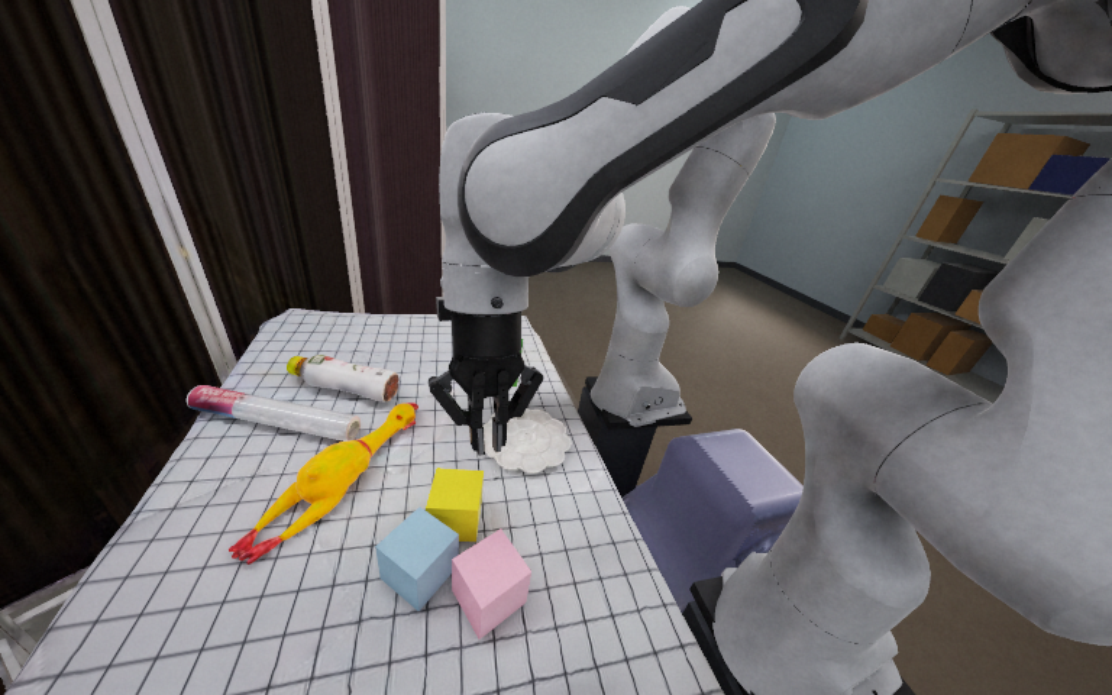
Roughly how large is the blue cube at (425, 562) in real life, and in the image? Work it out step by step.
True size ≈ 9.6 cm
Edge pixels: (391, 532), (445, 579)
Size in the image = √((445 − 391)² + (579 − 532)²) = 72 px
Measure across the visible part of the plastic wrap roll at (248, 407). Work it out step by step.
True size ≈ 30.2 cm
Edge pixels: (186, 395), (359, 430)
Size in the image = √((359 − 186)² + (430 − 395)²) = 177 px
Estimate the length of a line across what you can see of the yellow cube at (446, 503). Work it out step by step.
True size ≈ 7.3 cm
Edge pixels: (427, 502), (480, 506)
Size in the image = √((480 − 427)² + (506 − 502)²) = 53 px
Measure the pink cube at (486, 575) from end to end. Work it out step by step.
True size ≈ 9.5 cm
Edge pixels: (469, 548), (511, 614)
Size in the image = √((511 − 469)² + (614 − 548)²) = 78 px
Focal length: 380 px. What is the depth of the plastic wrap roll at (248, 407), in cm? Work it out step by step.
Distance = focal length × true size ÷ size in the image = 380 × 30.2 ÷ 177 = 64.8 cm
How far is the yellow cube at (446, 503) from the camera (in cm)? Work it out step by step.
Distance = focal length × true size ÷ size in the image = 380 × 7.3 ÷ 53 = 52.3 cm
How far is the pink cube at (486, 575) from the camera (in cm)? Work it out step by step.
Distance = focal length × true size ÷ size in the image = 380 × 9.5 ÷ 78 = 46.3 cm
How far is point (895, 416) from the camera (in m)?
0.30
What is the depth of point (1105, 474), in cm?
21.5
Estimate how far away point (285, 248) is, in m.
1.07
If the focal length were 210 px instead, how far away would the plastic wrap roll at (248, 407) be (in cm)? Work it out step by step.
Distance = focal length × true size ÷ size in the image = 210 × 30.2 ÷ 177 = 35.8 cm
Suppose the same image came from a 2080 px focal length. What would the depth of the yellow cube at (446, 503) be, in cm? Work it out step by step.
Distance = focal length × true size ÷ size in the image = 2080 × 7.3 ÷ 53 = 286.5 cm
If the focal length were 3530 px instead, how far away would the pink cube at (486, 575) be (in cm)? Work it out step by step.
Distance = focal length × true size ÷ size in the image = 3530 × 9.5 ÷ 78 = 429.9 cm
